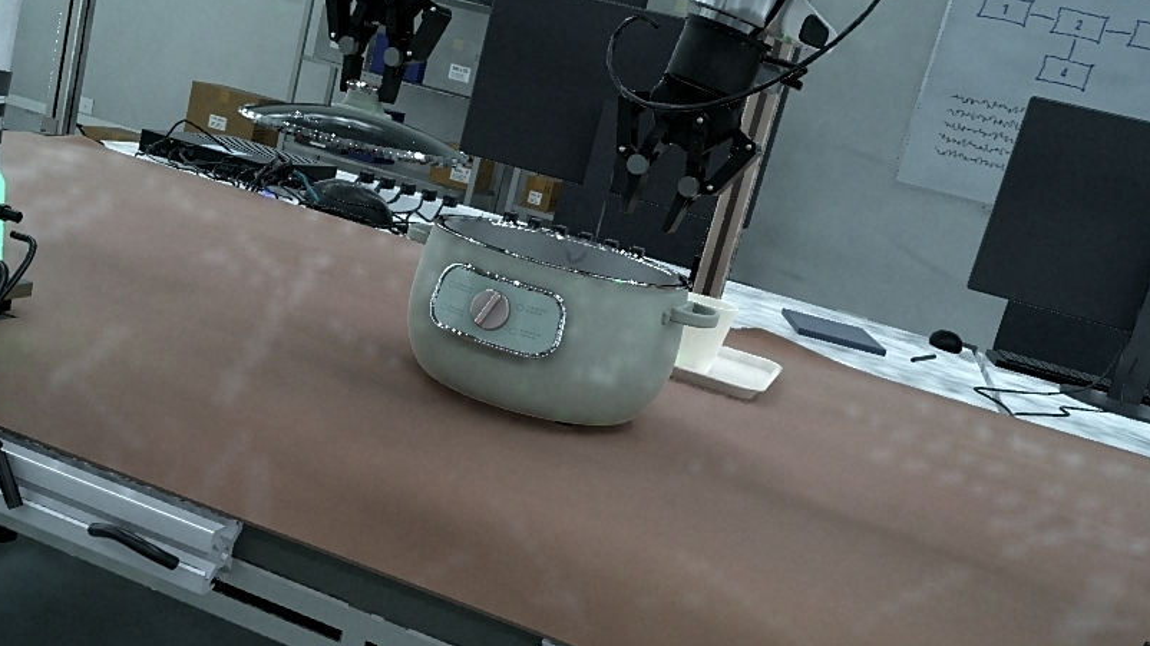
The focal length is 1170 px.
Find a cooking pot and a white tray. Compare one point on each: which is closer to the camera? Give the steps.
Cooking pot: at (495, 294), depth ≈ 96.2 cm
White tray: at (734, 373), depth ≈ 143.6 cm
Depths: 96.2 < 143.6
Answer: cooking pot
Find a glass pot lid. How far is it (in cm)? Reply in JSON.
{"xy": [366, 115], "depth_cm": 113.6}
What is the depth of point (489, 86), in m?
2.314
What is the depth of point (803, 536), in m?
0.890
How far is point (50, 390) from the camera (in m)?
0.801
